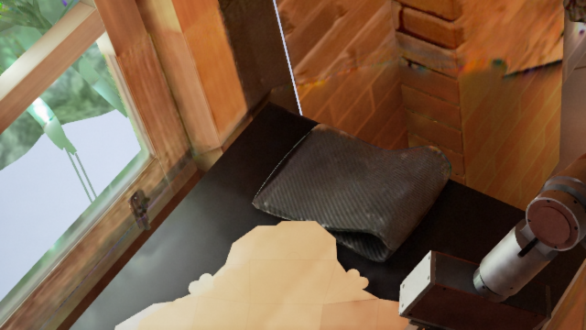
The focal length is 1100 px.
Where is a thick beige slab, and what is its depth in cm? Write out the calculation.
Position in the image: (235, 261)
Edge pixels: (193, 296), (268, 225)
Apparent size = √((268 − 193)² + (296 − 225)²) = 103 px
Real size ≈ 14.3 cm
Depth = focal length × real size / apparent size = 1100 × 14.3 / 103 = 152.7 cm
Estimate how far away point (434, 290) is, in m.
1.22
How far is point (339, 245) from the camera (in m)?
1.52
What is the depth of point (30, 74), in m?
1.42
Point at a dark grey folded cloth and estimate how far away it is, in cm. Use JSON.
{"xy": [353, 179], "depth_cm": 156.4}
